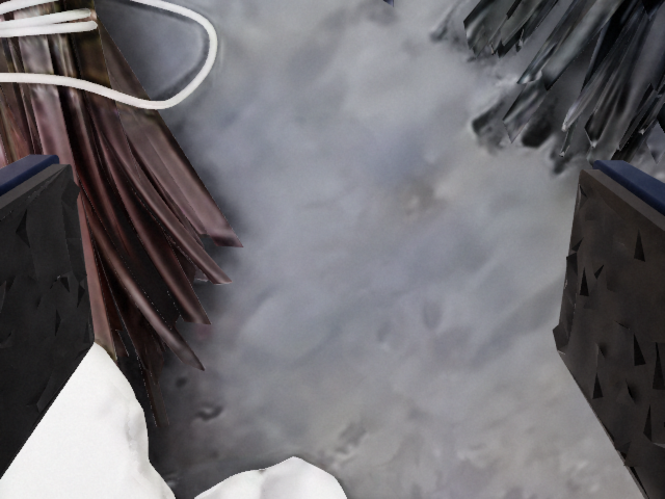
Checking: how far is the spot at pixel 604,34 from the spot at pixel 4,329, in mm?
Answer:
173 millimetres
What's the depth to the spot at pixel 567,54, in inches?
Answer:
7.0 inches
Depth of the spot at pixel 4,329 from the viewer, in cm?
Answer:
6.8 centimetres
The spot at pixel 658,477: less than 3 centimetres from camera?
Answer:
no
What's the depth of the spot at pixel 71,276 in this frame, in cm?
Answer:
8.5 centimetres
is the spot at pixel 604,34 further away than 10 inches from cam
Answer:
no
